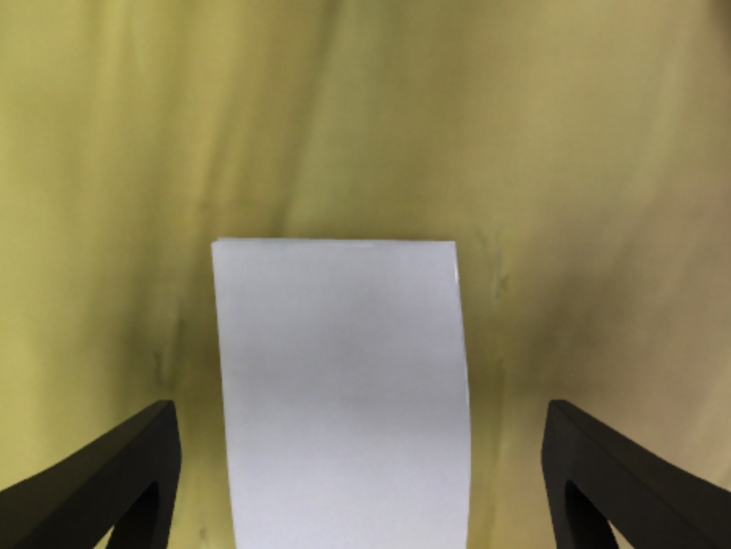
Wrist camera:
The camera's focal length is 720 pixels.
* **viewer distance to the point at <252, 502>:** 166 mm
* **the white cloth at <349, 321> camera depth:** 144 mm
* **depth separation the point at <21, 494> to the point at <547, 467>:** 44 mm
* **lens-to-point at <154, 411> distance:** 119 mm
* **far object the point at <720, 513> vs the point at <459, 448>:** the point at <459, 448>
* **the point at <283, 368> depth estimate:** 149 mm
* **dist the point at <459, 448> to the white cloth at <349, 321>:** 42 mm
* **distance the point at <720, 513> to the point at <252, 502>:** 111 mm
